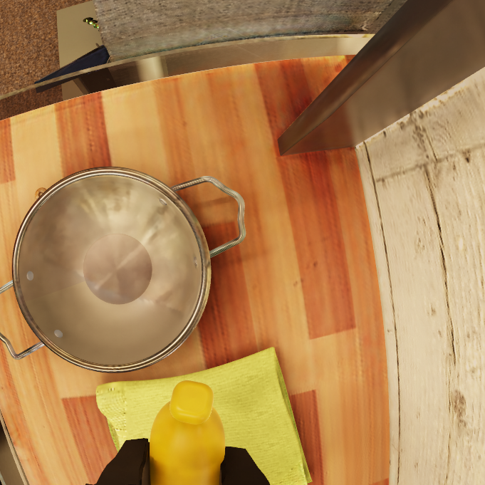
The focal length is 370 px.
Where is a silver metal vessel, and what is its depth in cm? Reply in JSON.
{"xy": [92, 298], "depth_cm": 19.6}
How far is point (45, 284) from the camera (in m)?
0.18
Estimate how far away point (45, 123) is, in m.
0.20
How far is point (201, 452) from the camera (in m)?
0.12
